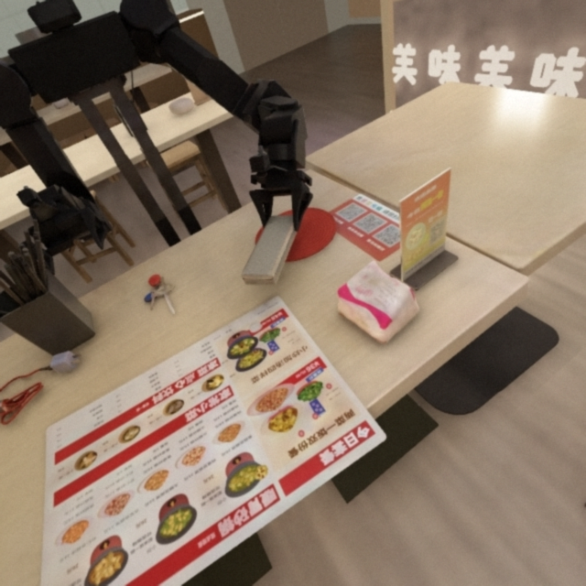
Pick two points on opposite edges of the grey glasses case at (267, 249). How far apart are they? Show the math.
Physical size ≈ 6.3 cm
Edge pixels: (255, 244), (286, 257)
Size in pixels = sqrt((286 - 255)^2 + (257 - 244)^2) = 34 px
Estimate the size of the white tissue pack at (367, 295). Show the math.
Physical size ≈ 10.6 cm
Edge pixels: (347, 280), (406, 324)
Size in pixels = sqrt((406 - 347)^2 + (324 - 280)^2) = 74 px
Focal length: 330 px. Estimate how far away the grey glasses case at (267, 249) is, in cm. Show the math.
Depth = focal length * physical size / size in pixels = 330 * 6.3 / 34 = 61.1 cm
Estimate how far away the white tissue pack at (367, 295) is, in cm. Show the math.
Depth = focal length * physical size / size in pixels = 330 * 10.6 / 74 = 47.3 cm
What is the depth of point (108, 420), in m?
0.511
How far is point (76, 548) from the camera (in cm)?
40.0
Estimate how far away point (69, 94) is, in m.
0.833
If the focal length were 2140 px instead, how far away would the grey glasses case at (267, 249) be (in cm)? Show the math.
Depth = focal length * physical size / size in pixels = 2140 * 6.3 / 34 = 396.5 cm
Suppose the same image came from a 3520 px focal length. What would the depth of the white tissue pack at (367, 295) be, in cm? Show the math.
Depth = focal length * physical size / size in pixels = 3520 * 10.6 / 74 = 504.2 cm
